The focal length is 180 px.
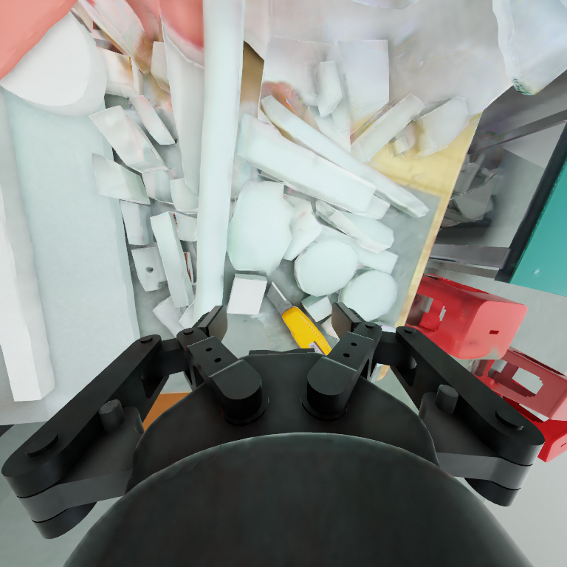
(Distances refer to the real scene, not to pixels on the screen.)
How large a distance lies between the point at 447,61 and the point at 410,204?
134 millimetres

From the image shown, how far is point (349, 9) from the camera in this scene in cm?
14.7

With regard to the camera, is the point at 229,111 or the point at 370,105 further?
the point at 370,105

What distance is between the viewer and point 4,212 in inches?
5.83

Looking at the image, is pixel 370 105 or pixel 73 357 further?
pixel 73 357

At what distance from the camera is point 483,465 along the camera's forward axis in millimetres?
50

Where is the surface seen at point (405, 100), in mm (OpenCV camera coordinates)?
(126, -189, 186)

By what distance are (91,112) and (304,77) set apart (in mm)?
187

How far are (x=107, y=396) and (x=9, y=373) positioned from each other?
0.248 metres

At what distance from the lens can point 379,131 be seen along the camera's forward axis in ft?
0.647

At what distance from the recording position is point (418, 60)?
0.181 m

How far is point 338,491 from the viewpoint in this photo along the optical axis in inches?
0.75

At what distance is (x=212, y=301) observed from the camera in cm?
18.3

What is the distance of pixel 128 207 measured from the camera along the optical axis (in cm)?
17.2

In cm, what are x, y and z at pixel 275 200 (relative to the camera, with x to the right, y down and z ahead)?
(-0.9, -8.5, 18.4)

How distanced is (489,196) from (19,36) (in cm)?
194.5

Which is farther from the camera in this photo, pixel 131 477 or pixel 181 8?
pixel 181 8
